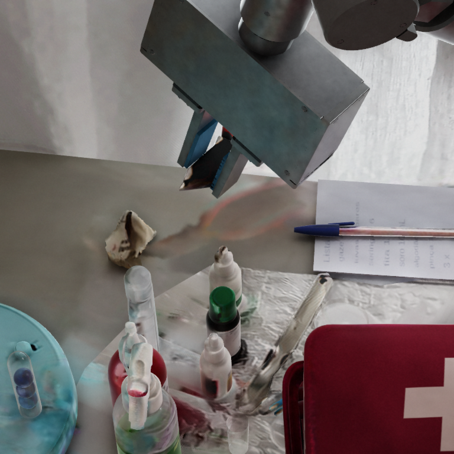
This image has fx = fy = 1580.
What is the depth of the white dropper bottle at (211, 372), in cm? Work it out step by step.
True span ~ 2.3 cm
Endpoints: (200, 374), (231, 371)
Span in pixels = sqrt((231 - 200)**2 + (374 - 371)**2) = 31 px
Depth = focal length * true span / span in pixels = 1580 * 2.3 / 31 = 117.2 cm
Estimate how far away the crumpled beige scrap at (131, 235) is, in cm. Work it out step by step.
True span ~ 4.2 cm
Endpoints: (117, 264), (140, 218)
Span in pixels = sqrt((140 - 117)**2 + (264 - 218)**2) = 51 px
Depth = focal length * true span / span in pixels = 1580 * 4.2 / 51 = 130.1 cm
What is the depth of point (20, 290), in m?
1.244
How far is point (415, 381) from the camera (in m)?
1.068
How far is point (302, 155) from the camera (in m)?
1.015
